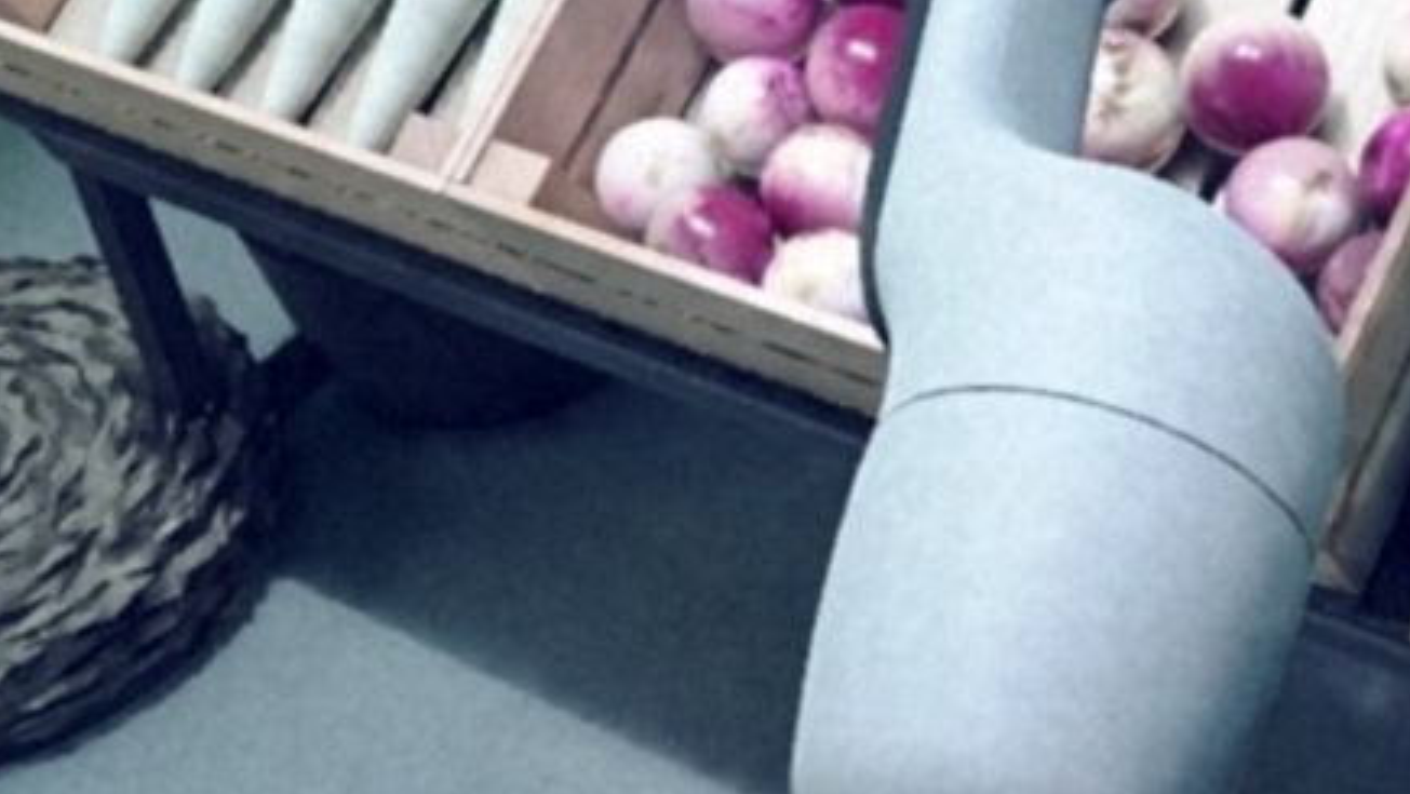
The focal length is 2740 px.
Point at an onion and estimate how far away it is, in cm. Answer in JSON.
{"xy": [1269, 69], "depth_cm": 119.4}
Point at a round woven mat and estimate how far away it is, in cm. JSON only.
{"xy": [27, 539], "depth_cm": 174.1}
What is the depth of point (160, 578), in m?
1.725
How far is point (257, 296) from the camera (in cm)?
206.7
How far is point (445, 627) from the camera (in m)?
1.764
